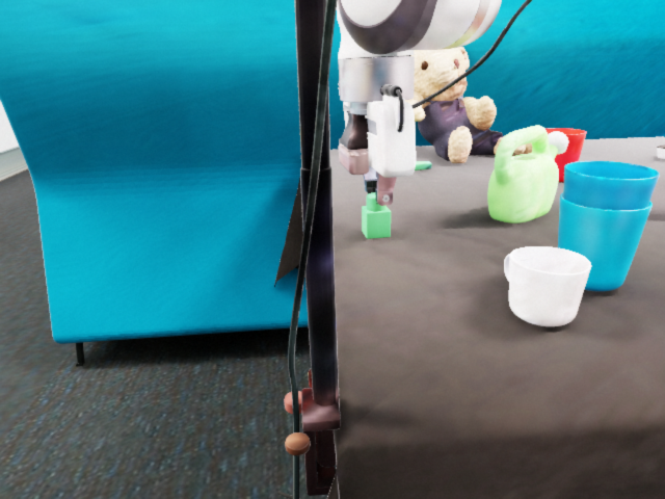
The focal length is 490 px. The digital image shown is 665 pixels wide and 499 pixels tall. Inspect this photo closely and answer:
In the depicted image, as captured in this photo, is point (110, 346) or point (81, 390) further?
point (110, 346)

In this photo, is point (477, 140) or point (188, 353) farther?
point (188, 353)

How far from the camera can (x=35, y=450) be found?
104.9 cm

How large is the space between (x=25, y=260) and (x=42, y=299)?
466mm

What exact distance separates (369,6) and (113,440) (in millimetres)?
1051

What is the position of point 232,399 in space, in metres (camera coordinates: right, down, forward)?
(-0.246, 0.368, 1.191)

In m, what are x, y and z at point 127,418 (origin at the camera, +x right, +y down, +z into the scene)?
(-0.481, 0.396, 1.137)

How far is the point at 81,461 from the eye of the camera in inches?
40.12

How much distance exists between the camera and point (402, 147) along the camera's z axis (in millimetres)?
497

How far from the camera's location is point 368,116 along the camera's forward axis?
54.7 cm

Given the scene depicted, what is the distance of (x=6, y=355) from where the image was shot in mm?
1397

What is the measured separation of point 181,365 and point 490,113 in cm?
100.7

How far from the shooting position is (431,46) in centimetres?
45.9

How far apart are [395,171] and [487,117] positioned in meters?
0.600

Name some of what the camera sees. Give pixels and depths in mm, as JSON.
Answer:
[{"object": "white cup", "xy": [554, 297], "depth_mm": 391}, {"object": "blue container", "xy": [619, 180], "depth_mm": 411}, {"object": "green watering can", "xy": [509, 191], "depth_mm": 635}]

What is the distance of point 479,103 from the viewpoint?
999mm

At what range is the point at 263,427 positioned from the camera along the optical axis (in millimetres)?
1098
